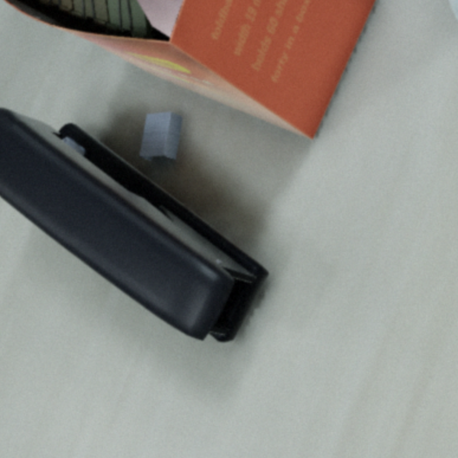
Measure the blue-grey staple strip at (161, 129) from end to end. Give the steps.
True span ≈ 1.6 cm
Edge pixels: (157, 156), (165, 112)
Apparent span = √((165 − 157)² + (156 − 112)²) = 45 px
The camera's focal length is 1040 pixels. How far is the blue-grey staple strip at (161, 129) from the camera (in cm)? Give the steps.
Distance = focal length × true span / apparent span = 1040 × 1.6 / 45 = 37.0 cm
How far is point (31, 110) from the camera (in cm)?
43.7
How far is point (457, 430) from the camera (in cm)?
27.7
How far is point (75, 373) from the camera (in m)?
0.379
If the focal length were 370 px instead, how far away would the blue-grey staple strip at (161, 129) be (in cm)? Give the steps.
Distance = focal length × true span / apparent span = 370 × 1.6 / 45 = 13.2 cm
